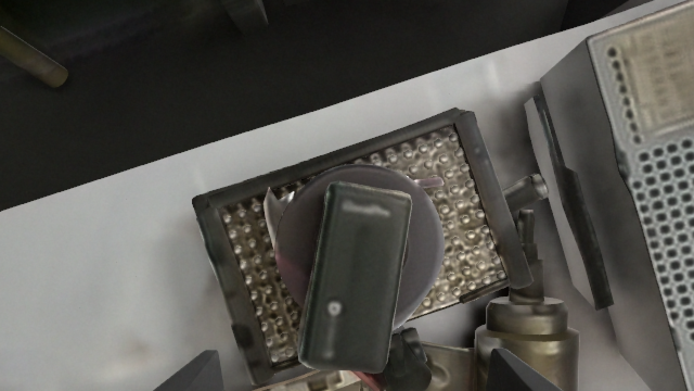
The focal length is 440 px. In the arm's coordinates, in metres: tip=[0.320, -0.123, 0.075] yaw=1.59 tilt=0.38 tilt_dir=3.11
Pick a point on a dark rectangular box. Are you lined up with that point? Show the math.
Dark rectangular box: at (358, 252)
Where the gripper would land: (348, 294)
Offset right in the picture ≈ 0.004 m
Offset up in the picture ≈ 0.017 m
Picture right, in the arm's axes = (cos(yaw), sin(yaw)) = (cos(1.59), sin(1.59)) = (-0.019, 1.000)
Picture up, in the arm's axes = (-sin(yaw), cos(yaw)) = (-1.000, -0.019)
Move = offset right × picture right + offset up × picture up = 0.004 × (-0.019, 1.000) + 0.017 × (-1.000, -0.019) = (-0.017, 0.004) m
Target = tip + move = (0.320, -0.123) + (-0.017, 0.004) = (0.303, -0.119) m
Length of the move = √((-0.017)² + 0.004²) = 0.017 m
Lined up (within 0.02 m)? 0.017 < 0.02, so yes
